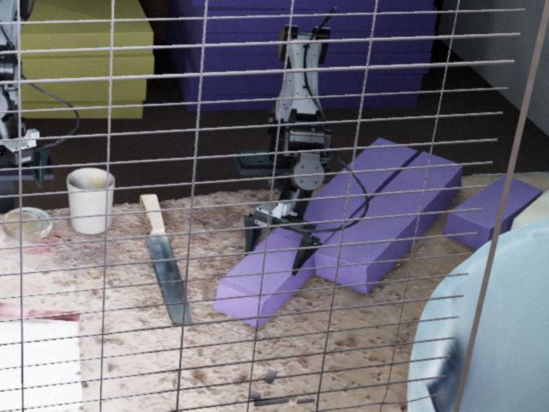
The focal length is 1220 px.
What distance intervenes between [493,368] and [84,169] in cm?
93.1

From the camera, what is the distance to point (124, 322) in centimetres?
220.5

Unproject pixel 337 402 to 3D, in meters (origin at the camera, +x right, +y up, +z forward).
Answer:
(0.107, -0.334, 2.071)

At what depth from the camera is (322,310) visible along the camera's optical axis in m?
1.145

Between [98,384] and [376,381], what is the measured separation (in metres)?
0.482

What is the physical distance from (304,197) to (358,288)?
0.218 m

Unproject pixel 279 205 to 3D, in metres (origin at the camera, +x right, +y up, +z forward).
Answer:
(0.009, 0.001, 2.207)

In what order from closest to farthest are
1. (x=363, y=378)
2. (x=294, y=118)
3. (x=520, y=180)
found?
(x=363, y=378), (x=294, y=118), (x=520, y=180)

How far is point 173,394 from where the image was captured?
6.715ft

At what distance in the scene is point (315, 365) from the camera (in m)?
2.152

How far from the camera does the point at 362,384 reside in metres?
2.117

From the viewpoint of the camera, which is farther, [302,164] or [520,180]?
[520,180]

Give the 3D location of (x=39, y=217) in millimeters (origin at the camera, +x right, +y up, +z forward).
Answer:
(-473, -23, 2447)

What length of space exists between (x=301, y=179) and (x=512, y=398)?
21.41 inches

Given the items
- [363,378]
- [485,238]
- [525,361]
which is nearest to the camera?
[525,361]

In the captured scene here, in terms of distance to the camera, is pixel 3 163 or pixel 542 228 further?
pixel 3 163

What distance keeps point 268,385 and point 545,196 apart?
2.862ft

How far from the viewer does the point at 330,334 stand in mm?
2235

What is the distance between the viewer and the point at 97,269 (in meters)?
2.341

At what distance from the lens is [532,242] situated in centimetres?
204.7

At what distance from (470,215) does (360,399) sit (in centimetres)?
60.7

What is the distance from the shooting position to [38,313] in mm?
2179

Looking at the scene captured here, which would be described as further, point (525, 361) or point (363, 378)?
point (363, 378)
